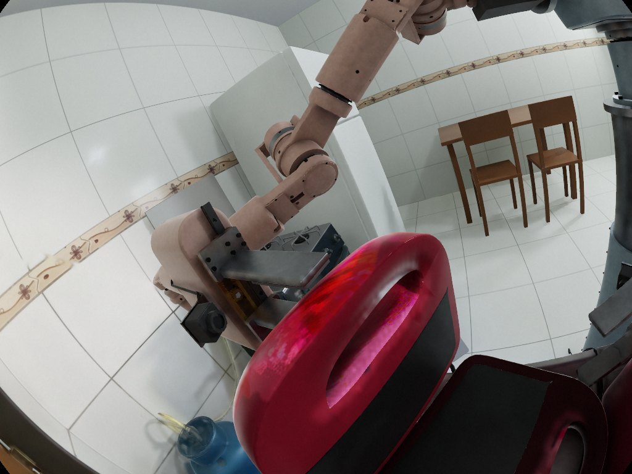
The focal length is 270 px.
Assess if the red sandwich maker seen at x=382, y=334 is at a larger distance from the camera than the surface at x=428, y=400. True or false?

false

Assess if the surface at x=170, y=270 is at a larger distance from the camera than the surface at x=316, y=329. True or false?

true

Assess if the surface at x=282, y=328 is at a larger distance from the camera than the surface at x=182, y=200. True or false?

false

